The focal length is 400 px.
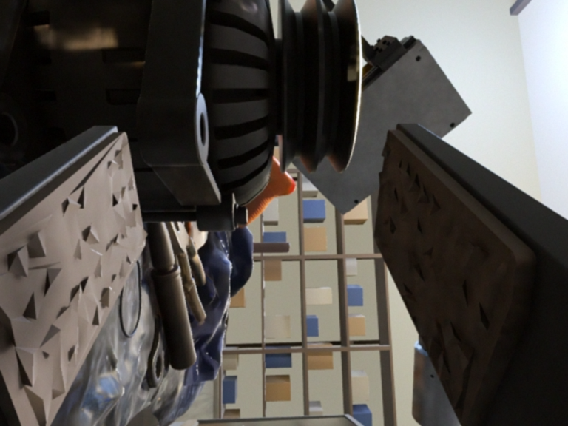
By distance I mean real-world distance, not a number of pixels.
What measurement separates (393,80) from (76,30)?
0.259 metres

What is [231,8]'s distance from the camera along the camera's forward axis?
15.5cm

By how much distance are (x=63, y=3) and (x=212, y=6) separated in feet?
0.183

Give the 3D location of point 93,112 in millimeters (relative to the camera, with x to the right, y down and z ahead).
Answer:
(-74, -39, 155)

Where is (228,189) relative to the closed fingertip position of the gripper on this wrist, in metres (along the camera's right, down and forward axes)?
(-0.021, -0.006, 0.104)

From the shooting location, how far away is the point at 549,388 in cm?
3.5

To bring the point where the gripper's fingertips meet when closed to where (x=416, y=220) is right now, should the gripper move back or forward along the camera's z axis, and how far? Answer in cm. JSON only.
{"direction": "back", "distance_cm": 2.0}

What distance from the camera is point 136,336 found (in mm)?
394

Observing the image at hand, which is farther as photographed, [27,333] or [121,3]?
[121,3]

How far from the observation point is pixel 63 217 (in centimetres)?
5.1

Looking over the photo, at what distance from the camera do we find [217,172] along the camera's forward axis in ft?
0.568

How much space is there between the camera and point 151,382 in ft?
1.386

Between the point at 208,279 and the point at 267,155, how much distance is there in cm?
41.8

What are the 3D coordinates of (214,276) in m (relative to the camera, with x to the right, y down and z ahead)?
(-0.101, 0.092, 0.580)

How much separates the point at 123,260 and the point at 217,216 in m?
0.114

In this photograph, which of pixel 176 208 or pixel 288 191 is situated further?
pixel 288 191

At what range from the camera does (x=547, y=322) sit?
36 mm

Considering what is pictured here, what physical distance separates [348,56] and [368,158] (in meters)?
0.201

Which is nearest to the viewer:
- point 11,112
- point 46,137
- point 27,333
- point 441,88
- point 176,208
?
point 27,333

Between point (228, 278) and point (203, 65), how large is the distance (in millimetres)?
473

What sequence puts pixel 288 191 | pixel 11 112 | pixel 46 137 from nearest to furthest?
pixel 11 112 < pixel 46 137 < pixel 288 191

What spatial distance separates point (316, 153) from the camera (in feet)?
0.635

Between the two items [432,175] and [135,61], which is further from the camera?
[135,61]

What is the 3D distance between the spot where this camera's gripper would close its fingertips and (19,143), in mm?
104

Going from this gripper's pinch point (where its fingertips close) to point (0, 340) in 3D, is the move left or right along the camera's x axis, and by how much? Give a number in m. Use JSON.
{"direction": "left", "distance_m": 0.023}

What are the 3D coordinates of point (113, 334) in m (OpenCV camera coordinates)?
(-0.143, 0.102, 0.335)

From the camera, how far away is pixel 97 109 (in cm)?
15.4
